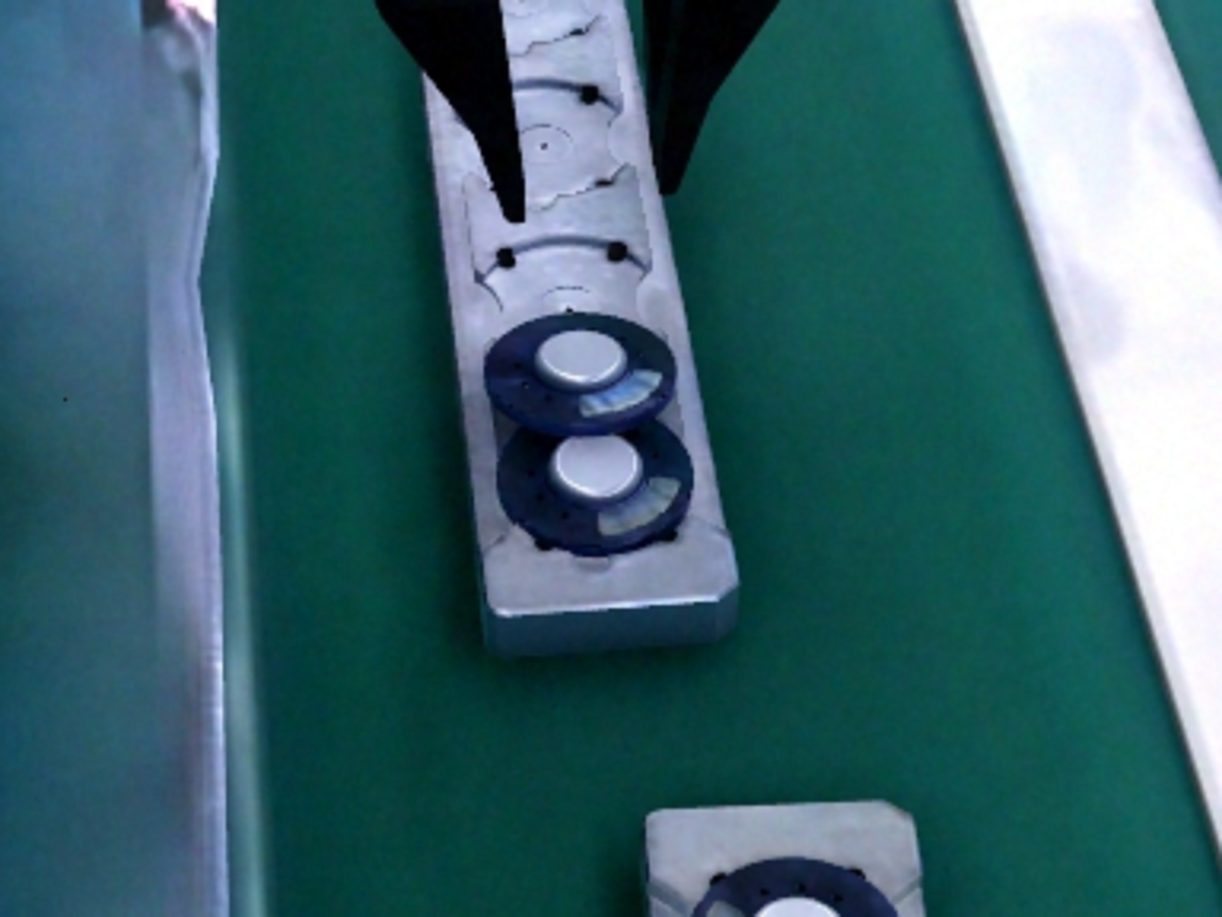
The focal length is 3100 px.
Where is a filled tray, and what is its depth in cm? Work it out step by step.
Pixel: (854, 835)
Opposite edges: (639, 858), (918, 858)
Size in the image = 918 - 639 = 279 px
Real size ~ 4.8 cm
Depth = focal length * real size / size in the image = 3100 * 4.8 / 279 = 53.3 cm
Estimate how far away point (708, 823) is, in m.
0.534
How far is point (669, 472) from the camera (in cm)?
58.8
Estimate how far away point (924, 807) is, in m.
0.555
